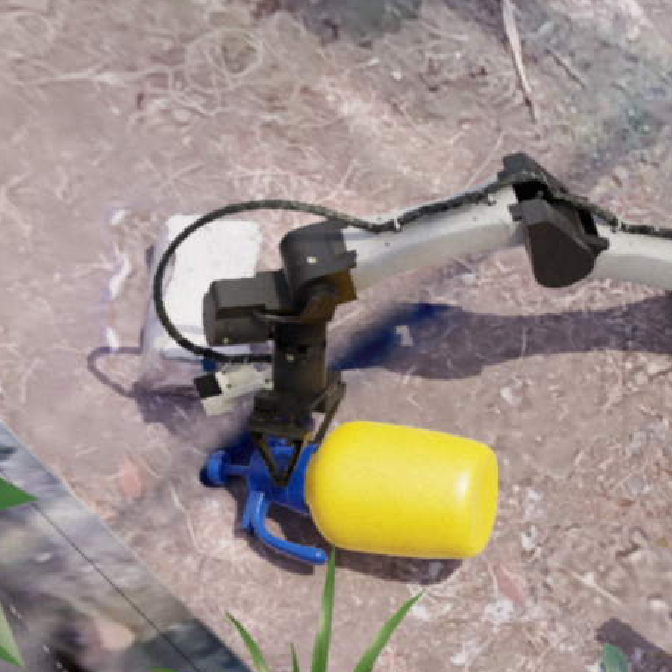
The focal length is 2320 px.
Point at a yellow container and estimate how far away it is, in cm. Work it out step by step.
Location: (375, 469)
Edge pixels: (306, 478), (496, 504)
Apparent span = √((496 − 306)² + (504 − 478)²) = 192 px
True span ≈ 20.2 cm
Depth = focal length × true span ÷ apparent span = 2320 × 20.2 ÷ 192 = 244.1 cm
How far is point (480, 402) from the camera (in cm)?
257.6
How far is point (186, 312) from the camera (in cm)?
257.0
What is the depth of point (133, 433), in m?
2.560
